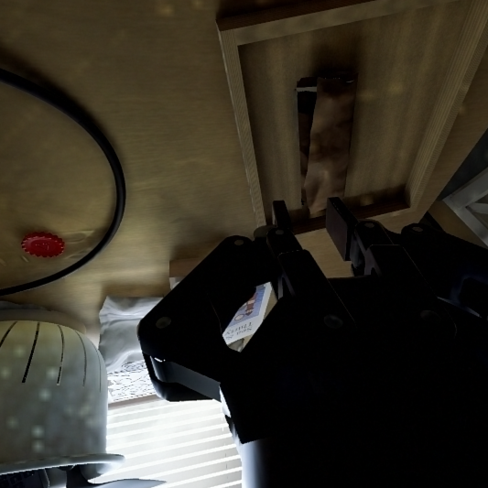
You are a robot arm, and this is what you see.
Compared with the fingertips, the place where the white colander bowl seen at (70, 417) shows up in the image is lower.
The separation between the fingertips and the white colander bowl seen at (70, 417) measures 30.3cm.
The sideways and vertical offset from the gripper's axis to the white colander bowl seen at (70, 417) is 20.8cm left and 22.0cm down.
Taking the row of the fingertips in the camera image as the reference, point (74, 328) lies below it.
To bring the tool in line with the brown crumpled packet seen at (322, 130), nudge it right.
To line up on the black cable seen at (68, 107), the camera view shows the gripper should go up.
